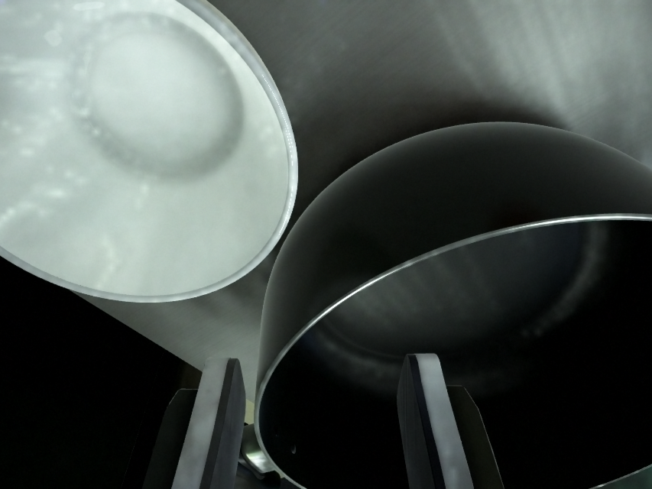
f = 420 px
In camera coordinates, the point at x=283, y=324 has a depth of 172 millimeters.
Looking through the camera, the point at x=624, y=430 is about 267 millimeters away.
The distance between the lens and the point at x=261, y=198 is 186 millimeters.
